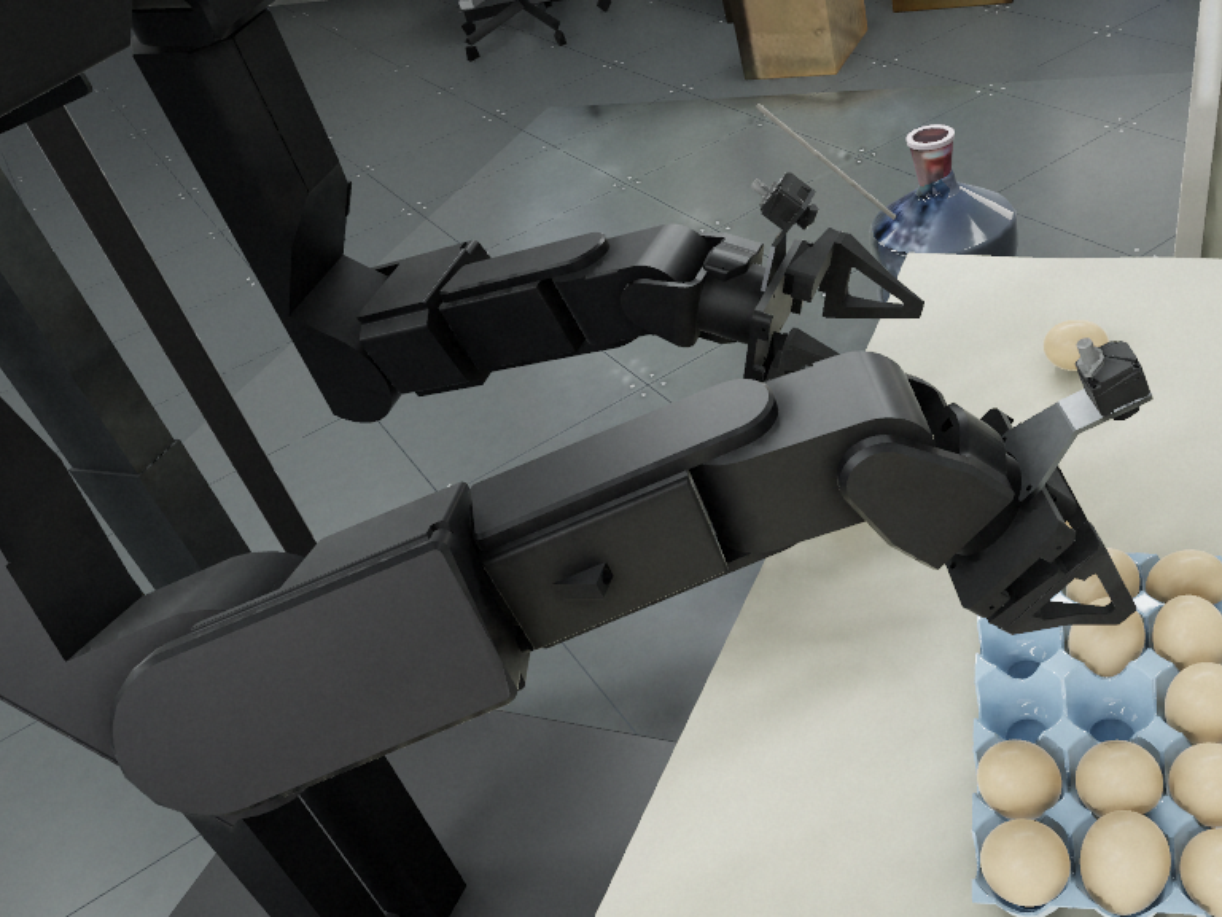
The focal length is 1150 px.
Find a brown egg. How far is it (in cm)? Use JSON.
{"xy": [1012, 855], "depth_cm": 54.7}
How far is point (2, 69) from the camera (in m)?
0.615
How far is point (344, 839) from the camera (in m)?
1.173
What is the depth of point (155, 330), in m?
1.290
